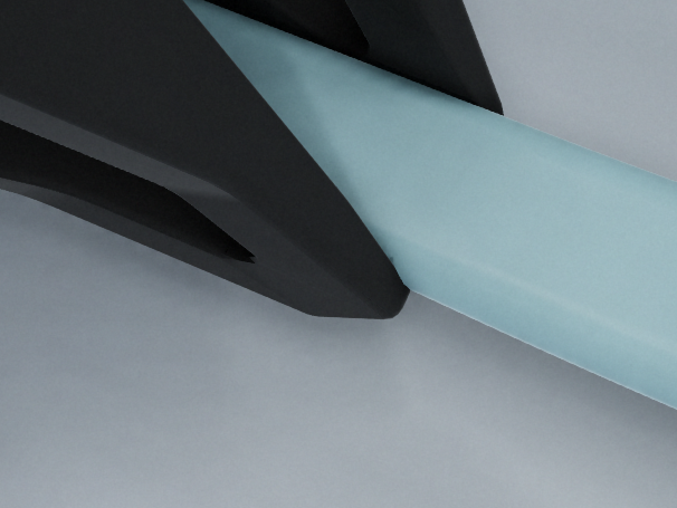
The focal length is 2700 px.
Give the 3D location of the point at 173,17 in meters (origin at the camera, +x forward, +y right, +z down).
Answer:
(0.225, -0.014, -0.020)

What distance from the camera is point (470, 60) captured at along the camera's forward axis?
26.5 cm

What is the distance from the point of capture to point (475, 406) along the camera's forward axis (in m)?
0.295

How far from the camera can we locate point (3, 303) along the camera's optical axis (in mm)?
301

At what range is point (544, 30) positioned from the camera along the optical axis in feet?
1.023

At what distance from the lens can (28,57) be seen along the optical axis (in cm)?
21.1

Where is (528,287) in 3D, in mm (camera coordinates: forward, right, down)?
(258, 18, 3)

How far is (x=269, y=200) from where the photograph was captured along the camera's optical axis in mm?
242

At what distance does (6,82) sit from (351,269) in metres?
0.055

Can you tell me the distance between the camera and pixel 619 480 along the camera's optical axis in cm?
29.1

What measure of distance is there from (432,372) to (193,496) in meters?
0.030

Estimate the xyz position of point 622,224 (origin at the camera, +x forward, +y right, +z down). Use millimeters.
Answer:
(259, 27, -3)

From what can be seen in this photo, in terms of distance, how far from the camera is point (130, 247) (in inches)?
11.94

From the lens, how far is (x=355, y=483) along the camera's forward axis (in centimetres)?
29.2

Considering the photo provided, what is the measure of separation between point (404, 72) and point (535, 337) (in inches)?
1.19

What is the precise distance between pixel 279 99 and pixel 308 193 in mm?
22
